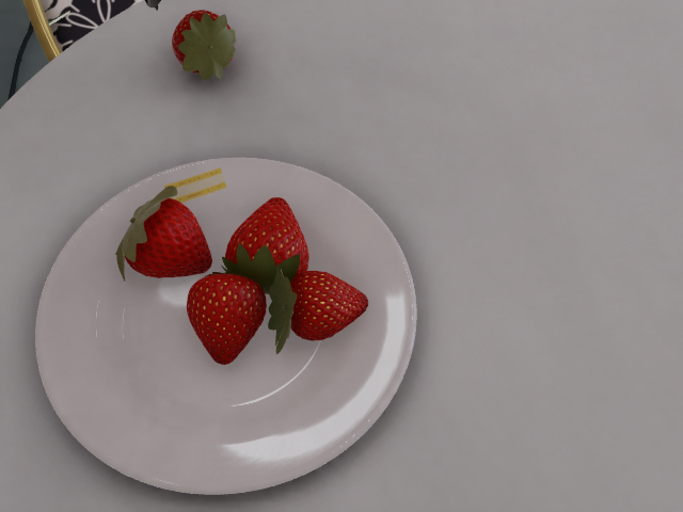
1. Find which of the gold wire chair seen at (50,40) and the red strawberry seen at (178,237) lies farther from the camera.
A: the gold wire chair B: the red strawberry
A
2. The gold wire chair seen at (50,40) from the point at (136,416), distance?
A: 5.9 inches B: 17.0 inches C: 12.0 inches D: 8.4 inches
B
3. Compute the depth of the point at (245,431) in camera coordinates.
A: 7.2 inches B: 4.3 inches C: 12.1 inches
C
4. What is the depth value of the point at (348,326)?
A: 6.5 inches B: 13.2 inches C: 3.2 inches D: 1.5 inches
B
